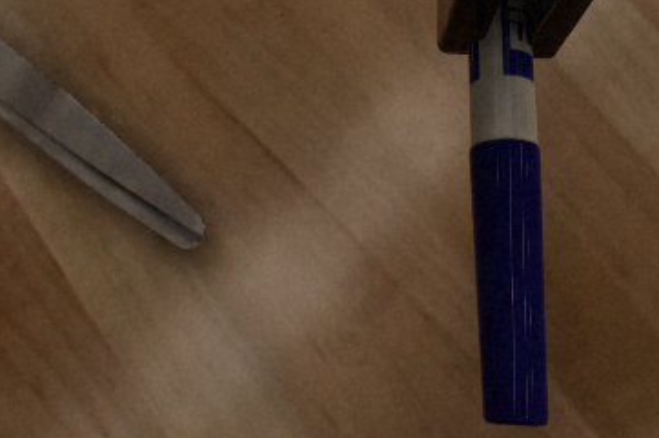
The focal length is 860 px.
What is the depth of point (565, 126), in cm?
21.7
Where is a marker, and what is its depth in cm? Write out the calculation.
Pixel: (496, 95)
Opposite edges: (468, 50), (531, 47)
Span in pixels = sqrt((531 - 468)^2 + (50 - 47)^2) = 63 px
Real span ≈ 1.1 cm
Distance from the camera = focal length * real span / span in pixels = 860 * 1.1 / 63 = 15.0 cm
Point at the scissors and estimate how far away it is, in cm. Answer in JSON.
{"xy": [48, 108], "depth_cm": 21.7}
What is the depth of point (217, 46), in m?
0.229
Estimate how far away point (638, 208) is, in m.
0.209
